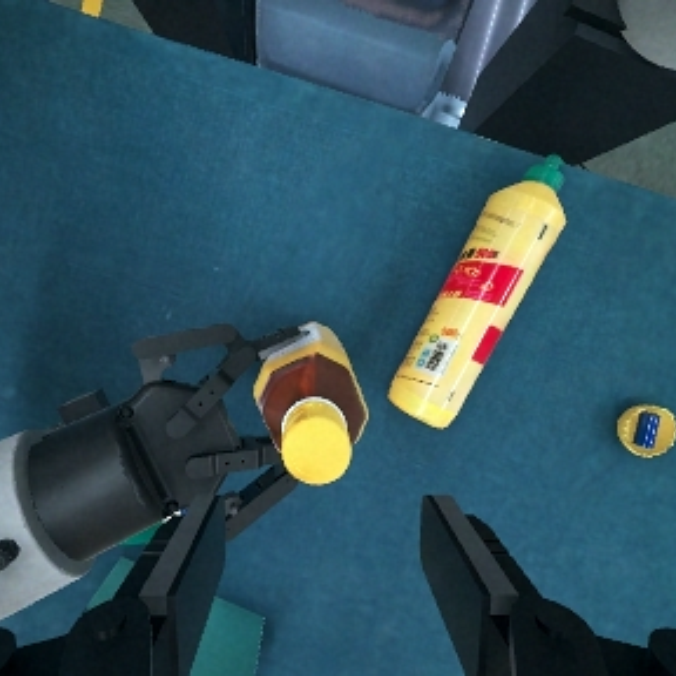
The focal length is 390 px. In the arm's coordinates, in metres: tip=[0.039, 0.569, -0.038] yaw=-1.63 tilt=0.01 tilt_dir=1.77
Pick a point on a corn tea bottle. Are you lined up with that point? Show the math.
Corn tea bottle: pixel (306, 369)
Spot straight below the gripper: (321, 451)
Offset right in the picture: about -0.006 m
Offset up in the picture: about 0.024 m
Picture right, in the arm's axes = (cos(yaw), sin(yaw)) = (cos(-1.63), sin(-1.63)) = (-0.059, -0.998)
Picture up, in the arm's axes = (-sin(yaw), cos(yaw)) = (0.998, -0.059)
Move = offset right * picture right + offset up * picture up = -0.006 * (-0.059, -0.998) + 0.024 * (0.998, -0.059) = (0.024, 0.005) m
New position = tip + move = (0.039, 0.569) + (0.024, 0.005) = (0.063, 0.574) m
Distance to move = sqrt(0.024^2 + 0.005^2) = 0.025 m
Lined up (within 0.02 m)? 0.025 >= 0.02, so no
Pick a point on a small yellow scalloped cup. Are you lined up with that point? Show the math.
Small yellow scalloped cup: pixel (670, 433)
Spot straight below the gripper: (321, 451)
Offset right in the picture: about 0.316 m
Offset up in the picture: about -0.066 m (as if seen from straight overhead; perspective puts the point's pixel above the landing spot)
Picture right, in the arm's axes = (cos(yaw), sin(yaw)) = (cos(-1.63), sin(-1.63)) = (-0.059, -0.998)
Picture up, in the arm's axes = (-sin(yaw), cos(yaw)) = (0.998, -0.059)
Move = offset right * picture right + offset up * picture up = 0.316 * (-0.059, -0.998) + (-0.066) * (0.998, -0.059) = (-0.085, -0.311) m
New position = tip + move = (0.039, 0.569) + (-0.085, -0.311) = (-0.046, 0.258) m
Distance to move = sqrt((-0.085)^2 + (-0.311)^2) = 0.322 m
Lined up (within 0.02 m)? 0.322 >= 0.02, so no
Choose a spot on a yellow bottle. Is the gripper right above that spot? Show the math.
Yellow bottle: pixel (538, 217)
Spot straight below the gripper: (321, 451)
Offset right in the picture: about 0.160 m
Offset up in the picture: about 0.115 m
Picture right, in the arm's axes = (cos(yaw), sin(yaw)) = (cos(-1.63), sin(-1.63)) = (-0.059, -0.998)
Picture up, in the arm's axes = (-sin(yaw), cos(yaw)) = (0.998, -0.059)
Move = offset right * picture right + offset up * picture up = 0.160 * (-0.059, -0.998) + 0.115 * (0.998, -0.059) = (0.105, -0.166) m
New position = tip + move = (0.039, 0.569) + (0.105, -0.166) = (0.144, 0.403) m
Distance to move = sqrt(0.105^2 + (-0.166)^2) = 0.196 m
Lined up (within 0.02 m)? 0.196 >= 0.02, so no
